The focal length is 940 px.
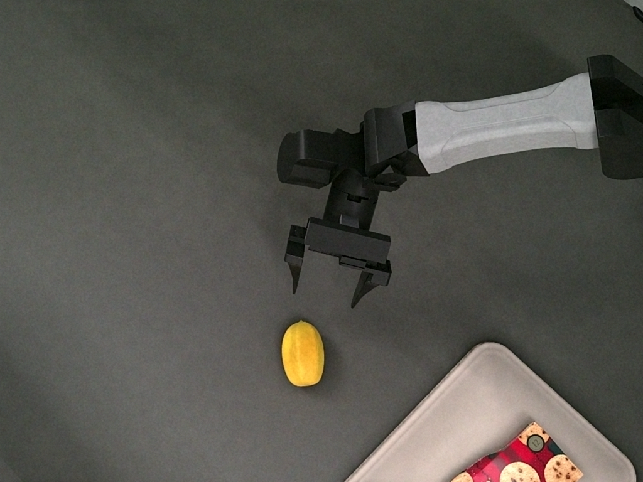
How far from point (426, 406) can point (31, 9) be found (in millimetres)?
823

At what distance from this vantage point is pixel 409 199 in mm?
1301

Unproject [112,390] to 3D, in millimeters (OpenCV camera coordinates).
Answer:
(-269, 193, 1207)

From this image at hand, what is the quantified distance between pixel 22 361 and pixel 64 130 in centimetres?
33.4

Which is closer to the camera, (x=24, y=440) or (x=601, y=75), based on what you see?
(x=601, y=75)

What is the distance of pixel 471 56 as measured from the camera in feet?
4.524

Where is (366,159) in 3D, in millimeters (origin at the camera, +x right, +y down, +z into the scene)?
(48, -88, 1003)

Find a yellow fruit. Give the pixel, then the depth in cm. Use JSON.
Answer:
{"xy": [310, 353], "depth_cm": 117.5}

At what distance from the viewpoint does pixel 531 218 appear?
1292 mm

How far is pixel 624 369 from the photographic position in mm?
1221

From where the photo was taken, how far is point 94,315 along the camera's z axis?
1241 mm

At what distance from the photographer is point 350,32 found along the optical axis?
1.391 metres

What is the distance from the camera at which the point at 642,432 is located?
1.193m

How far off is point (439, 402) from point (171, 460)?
0.346m

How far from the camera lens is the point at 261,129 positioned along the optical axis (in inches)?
52.59

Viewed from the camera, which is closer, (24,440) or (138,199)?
(24,440)

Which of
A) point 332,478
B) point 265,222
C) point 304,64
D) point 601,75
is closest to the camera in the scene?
point 601,75

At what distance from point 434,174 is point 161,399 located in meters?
0.483
